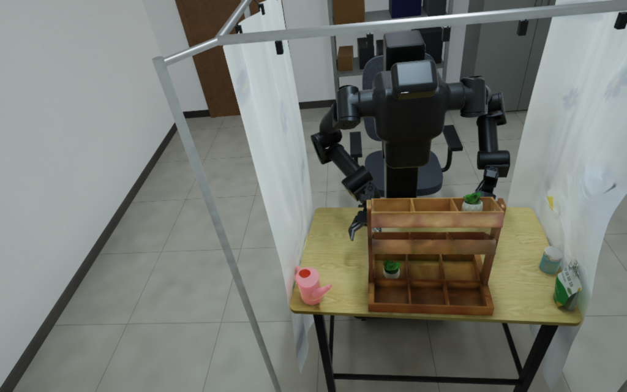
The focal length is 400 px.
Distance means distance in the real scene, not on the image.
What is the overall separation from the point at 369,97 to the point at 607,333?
5.934ft

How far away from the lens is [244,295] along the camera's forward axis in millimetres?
1206

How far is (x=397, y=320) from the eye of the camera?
7.455 feet

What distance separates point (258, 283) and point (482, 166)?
1.583m

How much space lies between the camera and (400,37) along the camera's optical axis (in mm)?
1592

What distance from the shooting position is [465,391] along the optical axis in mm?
1932

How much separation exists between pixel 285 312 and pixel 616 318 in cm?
180.8

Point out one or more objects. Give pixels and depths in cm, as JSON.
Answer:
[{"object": "brown wooden divider rack", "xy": [458, 267], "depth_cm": 158.4}, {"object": "pink watering can", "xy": [310, 291], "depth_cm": 147.3}, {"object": "blue tin", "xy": [551, 268], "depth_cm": 149.5}]

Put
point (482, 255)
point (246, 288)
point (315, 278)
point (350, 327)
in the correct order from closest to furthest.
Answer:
point (315, 278), point (482, 255), point (350, 327), point (246, 288)

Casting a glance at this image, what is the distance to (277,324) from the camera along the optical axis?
233.8 cm

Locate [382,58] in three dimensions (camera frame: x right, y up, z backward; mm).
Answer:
(418, 834, -2420)

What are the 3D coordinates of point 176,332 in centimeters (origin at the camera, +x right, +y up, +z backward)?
(-81.5, -81.2, -237.8)

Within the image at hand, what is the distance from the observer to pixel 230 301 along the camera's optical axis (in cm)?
251.0

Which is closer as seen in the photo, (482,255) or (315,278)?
(315,278)

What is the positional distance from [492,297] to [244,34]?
1247 millimetres

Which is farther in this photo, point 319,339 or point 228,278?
point 228,278

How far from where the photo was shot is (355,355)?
2136 mm

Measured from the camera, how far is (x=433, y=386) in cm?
196.7
